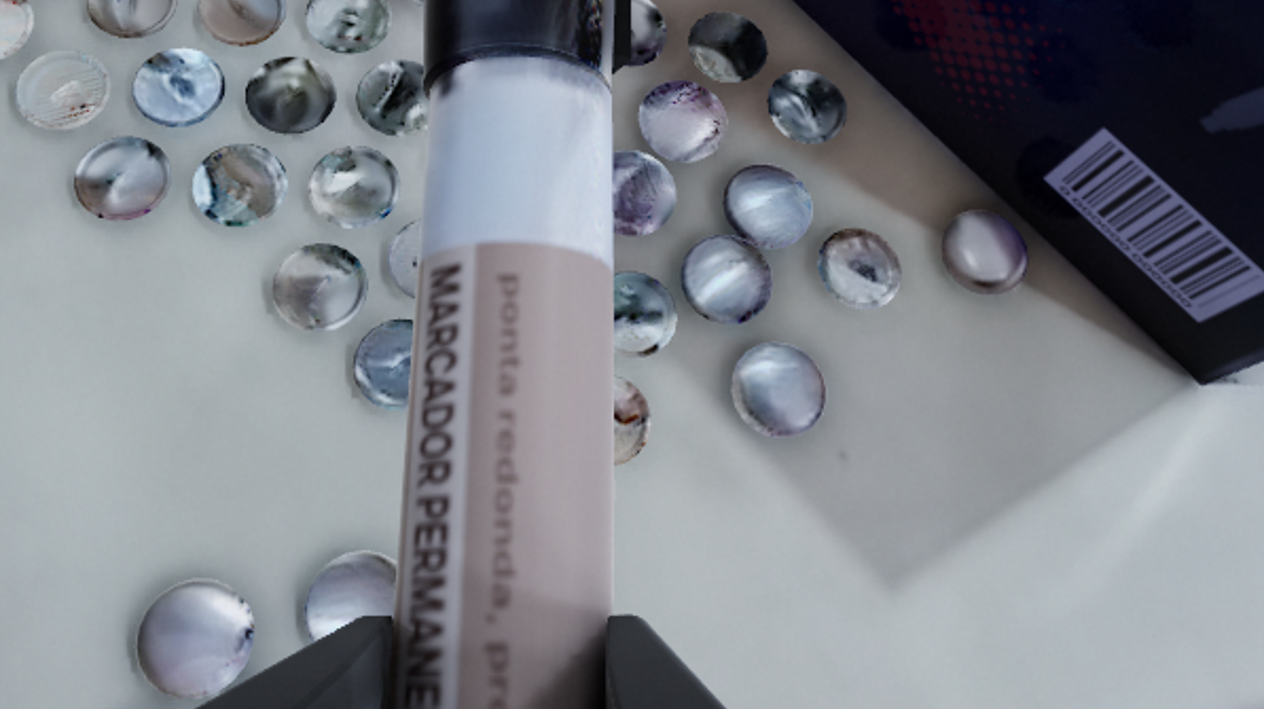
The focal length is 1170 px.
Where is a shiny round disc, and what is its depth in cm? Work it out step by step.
Position in the image: (212, 621)
Edge pixels: (136, 639), (254, 639)
Span in pixels = 254 - 136 = 118 px
Actual span ≈ 2.2 cm
Distance from the camera = focal length * actual span / span in pixels = 1170 * 2.2 / 118 = 21.8 cm
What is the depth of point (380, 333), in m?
0.253
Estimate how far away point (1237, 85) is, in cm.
21.9
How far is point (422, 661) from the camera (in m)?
0.091
